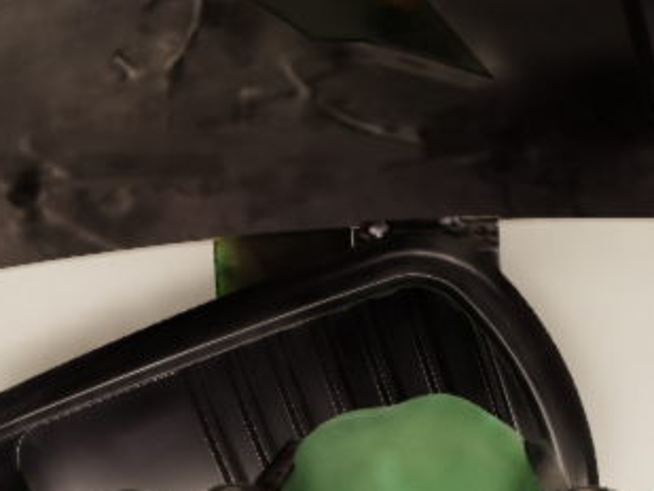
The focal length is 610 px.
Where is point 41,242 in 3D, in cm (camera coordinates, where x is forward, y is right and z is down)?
(109.2, -54.3, -2.7)

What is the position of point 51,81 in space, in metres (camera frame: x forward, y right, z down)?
(1.083, -0.528, -0.327)

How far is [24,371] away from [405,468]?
0.192 meters

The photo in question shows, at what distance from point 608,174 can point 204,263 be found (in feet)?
2.795

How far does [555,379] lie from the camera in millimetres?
173

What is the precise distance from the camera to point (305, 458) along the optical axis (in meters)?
0.126

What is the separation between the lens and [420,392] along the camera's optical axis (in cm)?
20.8

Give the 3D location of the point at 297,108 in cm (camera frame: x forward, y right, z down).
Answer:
(99.8, -5.3, -22.4)

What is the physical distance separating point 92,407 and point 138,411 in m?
0.022

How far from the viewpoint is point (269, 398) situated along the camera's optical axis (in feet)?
0.717

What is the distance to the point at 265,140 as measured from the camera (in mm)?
1008

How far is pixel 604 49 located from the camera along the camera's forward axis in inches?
35.71

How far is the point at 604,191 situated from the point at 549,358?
0.835 m

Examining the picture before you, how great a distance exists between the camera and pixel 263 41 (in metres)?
1.007

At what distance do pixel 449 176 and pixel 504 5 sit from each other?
30.6 centimetres

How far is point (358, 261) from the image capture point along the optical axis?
0.604ft

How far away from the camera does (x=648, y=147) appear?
2.942 ft
